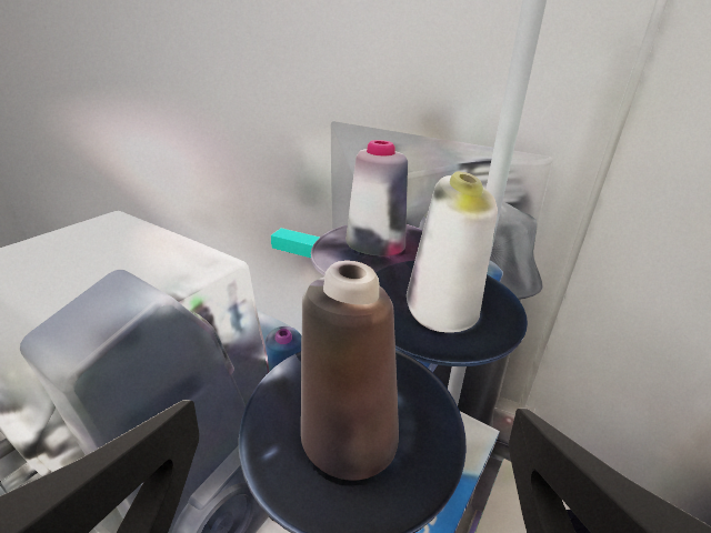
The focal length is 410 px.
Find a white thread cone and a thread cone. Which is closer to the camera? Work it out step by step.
White thread cone: at (437, 307), depth ≈ 32.7 cm
Thread cone: at (381, 234), depth ≈ 44.5 cm
Comparison: 32.7 < 44.5
Closer to the camera: white thread cone
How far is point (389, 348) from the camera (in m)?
0.198
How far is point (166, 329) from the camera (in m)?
0.320
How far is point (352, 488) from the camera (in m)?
0.225
